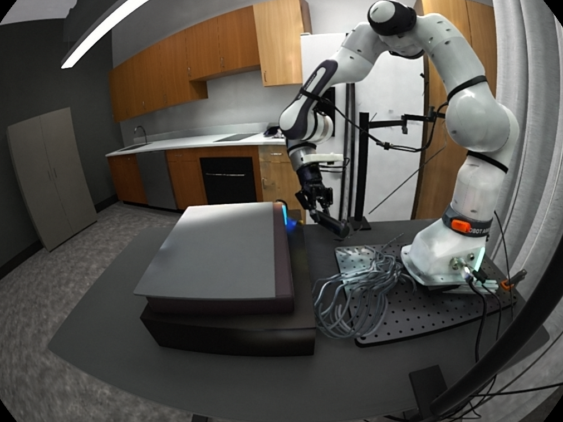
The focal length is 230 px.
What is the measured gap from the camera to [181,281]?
13.69 inches

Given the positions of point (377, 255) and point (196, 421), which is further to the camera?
point (196, 421)

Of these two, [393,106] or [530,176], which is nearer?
[530,176]

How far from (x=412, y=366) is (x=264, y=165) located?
1878 millimetres

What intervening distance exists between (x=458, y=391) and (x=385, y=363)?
159 millimetres

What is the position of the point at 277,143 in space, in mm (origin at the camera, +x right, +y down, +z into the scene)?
(-36, -559, 1866)

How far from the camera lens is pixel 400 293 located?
44.2 cm

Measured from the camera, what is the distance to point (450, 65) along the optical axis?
317 mm

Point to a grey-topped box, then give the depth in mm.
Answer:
[249, 269], 376 mm

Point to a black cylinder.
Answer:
(338,229)

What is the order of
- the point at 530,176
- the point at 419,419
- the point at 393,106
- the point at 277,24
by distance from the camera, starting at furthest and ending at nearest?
1. the point at 277,24
2. the point at 393,106
3. the point at 530,176
4. the point at 419,419

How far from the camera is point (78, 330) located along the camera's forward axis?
13.95 inches

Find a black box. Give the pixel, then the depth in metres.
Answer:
[169, 331], 0.332 metres

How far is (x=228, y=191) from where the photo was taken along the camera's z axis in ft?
7.389

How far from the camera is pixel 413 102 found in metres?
1.245

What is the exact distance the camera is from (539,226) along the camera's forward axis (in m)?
0.444

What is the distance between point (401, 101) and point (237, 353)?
1.598 m

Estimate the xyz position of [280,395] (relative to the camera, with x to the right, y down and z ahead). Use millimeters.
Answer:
(0, 291, 286)

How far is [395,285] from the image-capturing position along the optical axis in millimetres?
465

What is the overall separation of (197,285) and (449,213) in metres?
0.515
